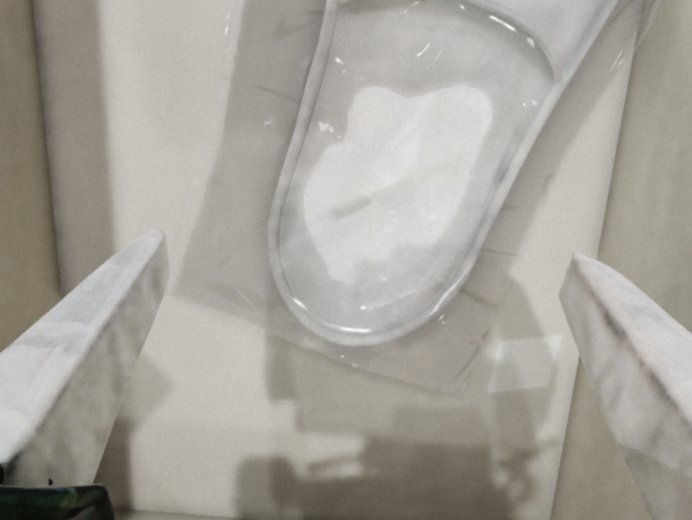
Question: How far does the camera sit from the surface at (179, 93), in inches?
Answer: Roughly 8.8 in.

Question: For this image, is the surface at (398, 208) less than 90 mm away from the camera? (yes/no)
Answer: No

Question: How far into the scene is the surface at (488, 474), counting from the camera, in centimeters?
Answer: It's roughly 27.6 cm from the lens.

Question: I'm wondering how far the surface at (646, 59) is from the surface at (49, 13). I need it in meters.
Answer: Close to 0.254 m.

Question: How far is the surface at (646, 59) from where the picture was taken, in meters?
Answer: Maybe 0.206 m.

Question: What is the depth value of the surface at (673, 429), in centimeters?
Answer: Maybe 8.6 cm.

